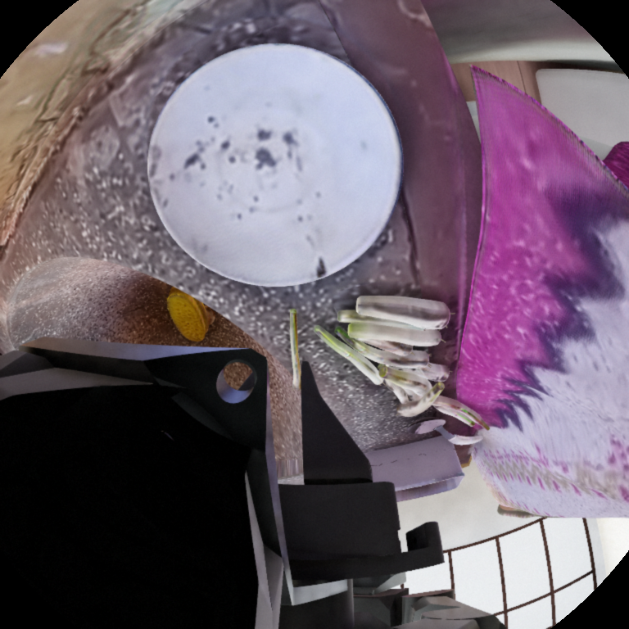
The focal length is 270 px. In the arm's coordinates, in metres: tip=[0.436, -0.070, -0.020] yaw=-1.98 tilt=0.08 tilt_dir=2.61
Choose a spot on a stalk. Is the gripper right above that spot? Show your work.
Stalk: pixel (295, 345)
Spot straight below the gripper: (290, 324)
Gap right in the image ~ 0.002 m
Gap up in the image ~ -0.013 m
Image right, in the arm's axes = (cos(yaw), sin(yaw)) = (cos(-1.98), sin(-1.98)) = (-0.398, -0.917)
Image up, in the arm's axes = (-sin(yaw), cos(yaw)) = (0.917, -0.398)
Move = gap right * image right + gap up * image up = 0.002 * (-0.398, -0.917) + (-0.013) * (0.917, -0.398) = (-0.013, 0.003) m
Target = tip + move = (0.436, -0.070) + (-0.013, 0.003) = (0.423, -0.067) m
Length of the move = sqrt((-0.013)**2 + 0.003**2) = 0.013 m
Lined up (within 0.02 m)? 0.013 < 0.02, so yes
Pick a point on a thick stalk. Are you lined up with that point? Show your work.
Thick stalk: pixel (412, 312)
Spot straight below the gripper: (290, 324)
Gap right in the image ~ 0.069 m
Gap up in the image ~ 0.024 m
Image right, in the arm's axes = (cos(yaw), sin(yaw)) = (cos(-1.98), sin(-1.98)) = (-0.398, -0.917)
Image up, in the arm's axes = (-sin(yaw), cos(yaw)) = (0.917, -0.398)
Move = gap right * image right + gap up * image up = 0.069 * (-0.398, -0.917) + 0.024 * (0.917, -0.398) = (-0.005, -0.073) m
Target = tip + move = (0.436, -0.070) + (-0.005, -0.073) = (0.431, -0.143) m
Length of the move = sqrt((-0.005)**2 + (-0.073)**2) = 0.073 m
Lined up (within 0.02 m)? 0.073 >= 0.02, so no
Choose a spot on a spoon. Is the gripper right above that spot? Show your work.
Spoon: pixel (432, 425)
Spot straight below the gripper: (290, 324)
Gap right in the image ~ 0.146 m
Gap up in the image ~ -0.149 m
Image right, in the arm's axes = (cos(yaw), sin(yaw)) = (cos(-1.98), sin(-1.98)) = (-0.398, -0.917)
Image up, in the arm's axes = (-sin(yaw), cos(yaw)) = (0.917, -0.398)
Move = gap right * image right + gap up * image up = 0.146 * (-0.398, -0.917) + (-0.149) * (0.917, -0.398) = (-0.195, -0.075) m
Target = tip + move = (0.436, -0.070) + (-0.195, -0.075) = (0.241, -0.145) m
Length of the move = sqrt((-0.195)**2 + (-0.075)**2) = 0.209 m
Lined up (within 0.02 m)? 0.209 >= 0.02, so no
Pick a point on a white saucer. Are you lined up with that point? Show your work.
White saucer: pixel (232, 191)
Spot straight below the gripper: (290, 324)
Gap right in the image ~ -0.022 m
Gap up in the image ~ 0.086 m
Image right, in the arm's axes = (cos(yaw), sin(yaw)) = (cos(-1.98), sin(-1.98)) = (-0.398, -0.917)
Image up, in the arm's axes = (-sin(yaw), cos(yaw)) = (0.917, -0.398)
Move = gap right * image right + gap up * image up = -0.022 * (-0.398, -0.917) + 0.086 * (0.917, -0.398) = (0.088, -0.014) m
Target = tip + move = (0.436, -0.070) + (0.088, -0.014) = (0.524, -0.084) m
Length of the move = sqrt(0.088**2 + (-0.014)**2) = 0.089 m
Lined up (within 0.02 m)? 0.089 >= 0.02, so no
